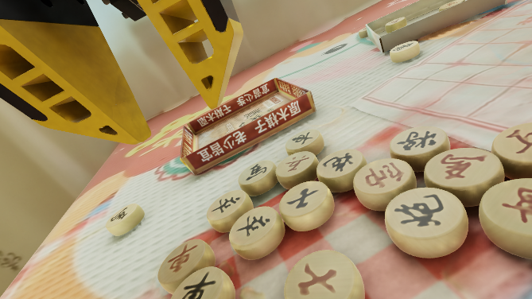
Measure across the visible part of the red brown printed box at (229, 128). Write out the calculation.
True size ≈ 13.0 cm
Edges: (179, 155), (306, 89)
Size in the image = sqrt((306 - 179)^2 + (155 - 89)^2) = 143 px
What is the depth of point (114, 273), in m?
0.163
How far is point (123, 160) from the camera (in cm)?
40.6
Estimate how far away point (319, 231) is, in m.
0.123
